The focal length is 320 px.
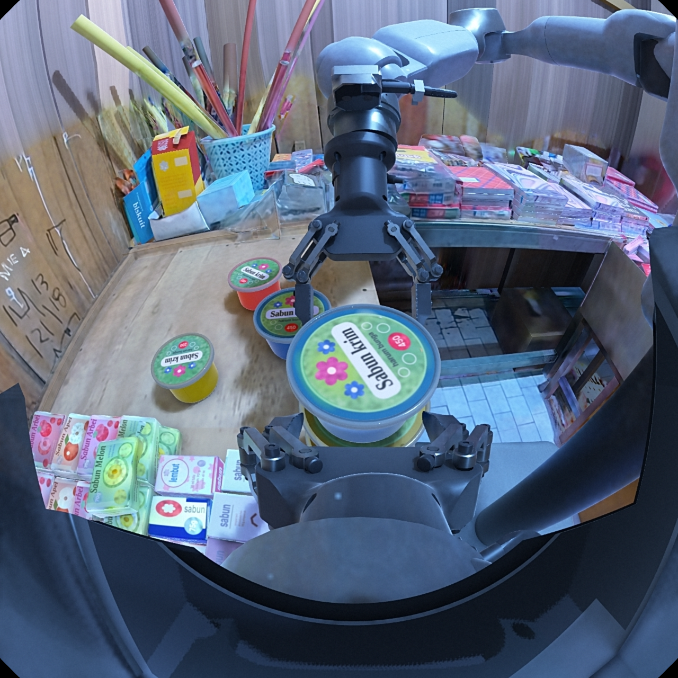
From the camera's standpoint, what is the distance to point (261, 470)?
11.6cm

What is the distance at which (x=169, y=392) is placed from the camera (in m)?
0.436

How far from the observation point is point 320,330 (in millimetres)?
253

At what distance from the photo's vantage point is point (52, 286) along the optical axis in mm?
476

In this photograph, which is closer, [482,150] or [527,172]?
[527,172]

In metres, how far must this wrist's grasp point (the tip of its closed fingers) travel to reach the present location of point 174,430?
0.282

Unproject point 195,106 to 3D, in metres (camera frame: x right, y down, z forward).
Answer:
(-0.368, -0.597, 0.616)

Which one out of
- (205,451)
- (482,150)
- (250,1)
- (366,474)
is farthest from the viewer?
(482,150)

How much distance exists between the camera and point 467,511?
0.108 meters

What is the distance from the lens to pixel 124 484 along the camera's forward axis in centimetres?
26.7

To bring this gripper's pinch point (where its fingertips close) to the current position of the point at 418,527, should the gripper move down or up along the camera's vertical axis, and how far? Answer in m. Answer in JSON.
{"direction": "up", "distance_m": 0.025}

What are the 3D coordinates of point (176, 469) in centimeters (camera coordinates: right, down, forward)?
(-18.3, 14.6, 30.9)

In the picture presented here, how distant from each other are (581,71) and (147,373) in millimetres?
2038

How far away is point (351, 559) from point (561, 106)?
1.844 m

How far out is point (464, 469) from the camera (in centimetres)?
11.8

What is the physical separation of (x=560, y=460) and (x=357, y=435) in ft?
1.382

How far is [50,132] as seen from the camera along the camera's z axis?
0.386m

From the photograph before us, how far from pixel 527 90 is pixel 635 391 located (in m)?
1.474

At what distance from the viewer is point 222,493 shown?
273 millimetres

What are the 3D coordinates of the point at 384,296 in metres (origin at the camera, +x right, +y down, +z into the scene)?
(0.262, -0.241, 1.812)

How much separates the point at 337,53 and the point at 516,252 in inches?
65.74

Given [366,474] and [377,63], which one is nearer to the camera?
[366,474]

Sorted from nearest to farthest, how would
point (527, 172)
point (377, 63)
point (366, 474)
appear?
point (366, 474)
point (377, 63)
point (527, 172)

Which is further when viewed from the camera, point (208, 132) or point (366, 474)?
point (208, 132)

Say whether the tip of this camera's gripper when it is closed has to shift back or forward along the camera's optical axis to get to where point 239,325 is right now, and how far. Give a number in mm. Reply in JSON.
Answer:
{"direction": "forward", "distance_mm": 295}

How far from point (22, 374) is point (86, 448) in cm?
28.4

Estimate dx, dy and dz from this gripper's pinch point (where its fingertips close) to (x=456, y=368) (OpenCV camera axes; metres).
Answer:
(0.465, 0.064, 1.018)
